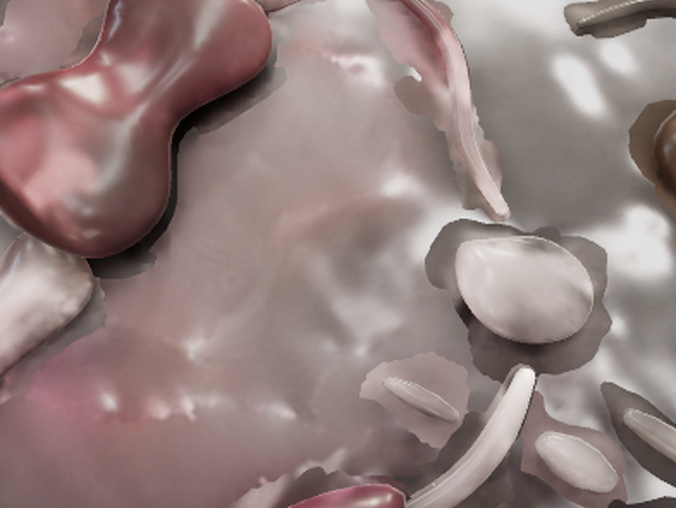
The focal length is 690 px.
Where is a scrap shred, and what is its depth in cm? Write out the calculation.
Pixel: (408, 4)
Edges: (395, 92), (469, 72)
Apparent size = √((469 - 395)² + (92 - 72)²) = 77 px
Physical size ≈ 1.9 cm
Distance = focal length × physical size / apparent size = 690 × 1.9 / 77 = 17.0 cm
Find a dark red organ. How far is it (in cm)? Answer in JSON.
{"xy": [210, 49], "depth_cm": 16.8}
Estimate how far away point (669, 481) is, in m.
0.165
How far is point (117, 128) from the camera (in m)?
0.165
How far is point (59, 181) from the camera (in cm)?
16.2
